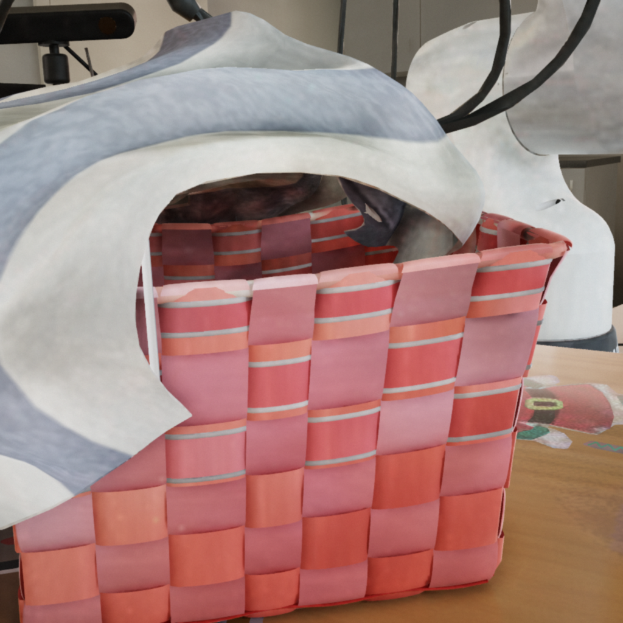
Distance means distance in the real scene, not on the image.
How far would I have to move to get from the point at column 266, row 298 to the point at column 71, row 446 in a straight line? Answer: I get 4.6 cm.
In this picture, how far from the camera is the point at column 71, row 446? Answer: Roughly 13.7 cm from the viewpoint.
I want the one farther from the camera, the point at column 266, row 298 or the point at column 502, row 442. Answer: It's the point at column 502, row 442.
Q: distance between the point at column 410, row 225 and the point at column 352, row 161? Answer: Close to 6.4 cm.
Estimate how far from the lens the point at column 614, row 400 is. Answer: 33.2 cm from the camera.
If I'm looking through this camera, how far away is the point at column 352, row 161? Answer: Approximately 16.4 cm.
